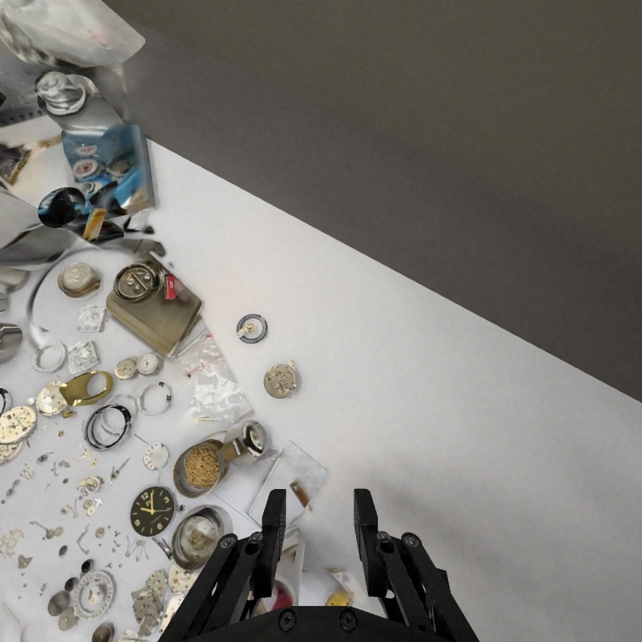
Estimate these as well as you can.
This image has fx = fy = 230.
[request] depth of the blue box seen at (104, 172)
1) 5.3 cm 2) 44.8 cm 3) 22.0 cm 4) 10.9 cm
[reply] 3)
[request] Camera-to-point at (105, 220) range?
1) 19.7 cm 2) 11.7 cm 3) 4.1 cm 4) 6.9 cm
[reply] 1)
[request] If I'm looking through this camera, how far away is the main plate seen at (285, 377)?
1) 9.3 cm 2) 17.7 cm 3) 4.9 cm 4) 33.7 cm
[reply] 2)
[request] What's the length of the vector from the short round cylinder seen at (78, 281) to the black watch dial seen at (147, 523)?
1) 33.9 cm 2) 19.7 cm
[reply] 2)
